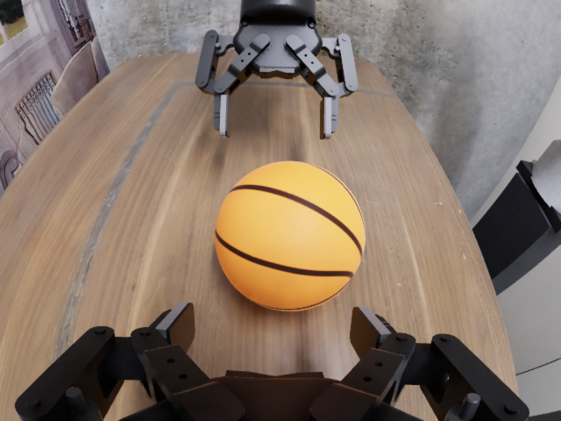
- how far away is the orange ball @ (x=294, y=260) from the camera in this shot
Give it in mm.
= 158
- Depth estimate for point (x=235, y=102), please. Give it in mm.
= 464
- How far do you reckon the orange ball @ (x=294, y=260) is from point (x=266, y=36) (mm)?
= 191
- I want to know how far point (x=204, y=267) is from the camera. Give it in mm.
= 257
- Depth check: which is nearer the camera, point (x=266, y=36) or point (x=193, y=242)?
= point (x=266, y=36)
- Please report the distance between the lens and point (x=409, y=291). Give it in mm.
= 249
